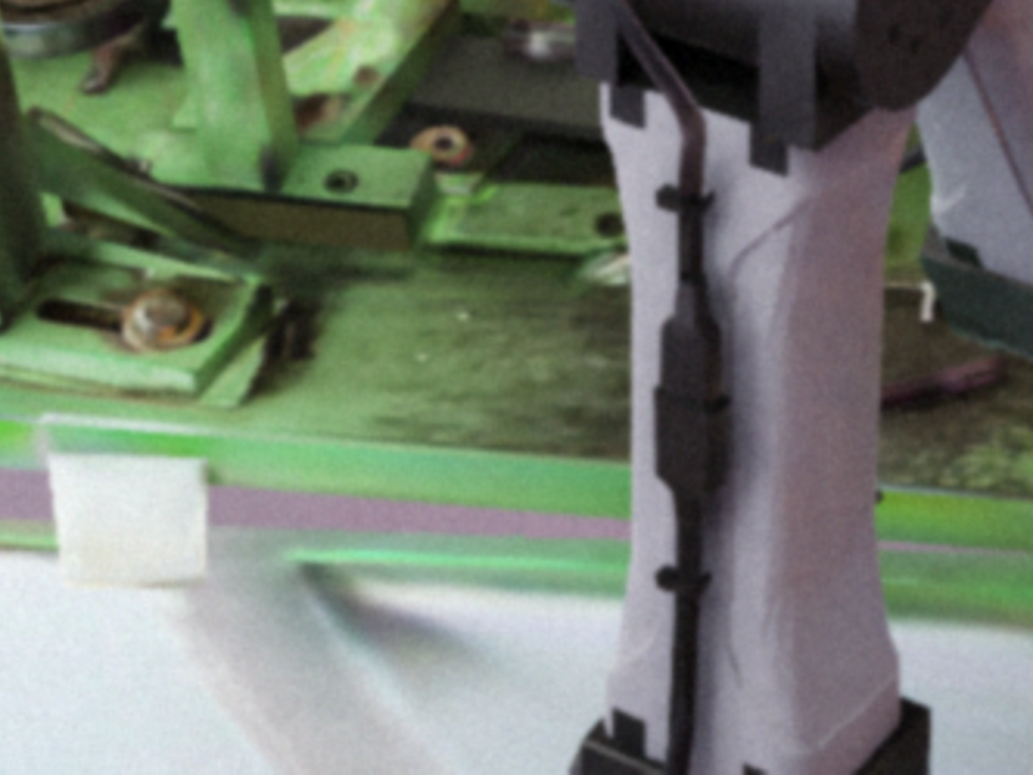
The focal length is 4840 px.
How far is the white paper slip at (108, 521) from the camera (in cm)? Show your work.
Actual span ≈ 5.0 cm
Edge pixels: (56, 521), (204, 521)
Span in pixels = 204 − 56 = 148 px
Distance = focal length × actual span / span in pixels = 4840 × 5.0 / 148 = 163.5 cm
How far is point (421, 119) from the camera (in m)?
1.676
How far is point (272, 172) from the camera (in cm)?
162.6
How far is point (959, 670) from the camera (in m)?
1.562
